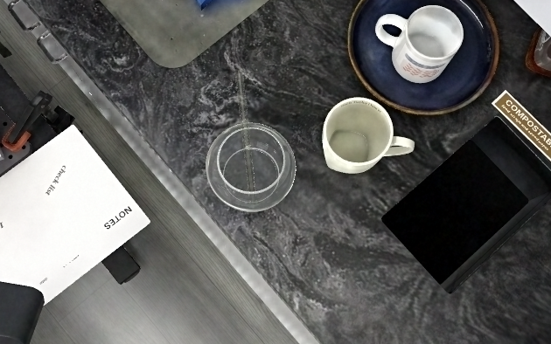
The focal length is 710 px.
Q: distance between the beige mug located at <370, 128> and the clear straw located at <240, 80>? 19.0 cm
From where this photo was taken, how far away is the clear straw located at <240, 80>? 88.8 cm
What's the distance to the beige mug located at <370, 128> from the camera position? 94.6 cm
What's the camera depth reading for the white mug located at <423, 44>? 106.1 cm
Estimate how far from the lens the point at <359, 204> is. 102.4 cm
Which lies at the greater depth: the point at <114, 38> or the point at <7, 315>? The point at <114, 38>
